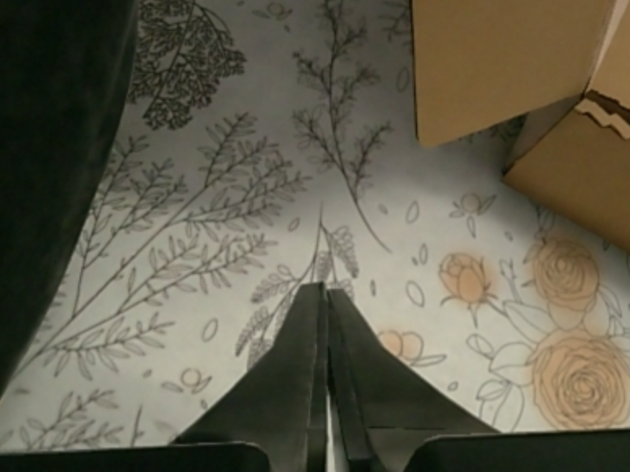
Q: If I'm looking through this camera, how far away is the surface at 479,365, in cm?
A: Somewhere near 24.5 cm.
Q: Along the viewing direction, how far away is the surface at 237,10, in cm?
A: 27.5 cm from the camera.
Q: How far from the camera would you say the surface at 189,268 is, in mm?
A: 243 mm or so.
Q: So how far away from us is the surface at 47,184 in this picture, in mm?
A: It's roughly 165 mm from the lens.
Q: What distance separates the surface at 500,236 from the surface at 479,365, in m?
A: My estimate is 0.050 m.
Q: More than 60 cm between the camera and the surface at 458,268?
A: No
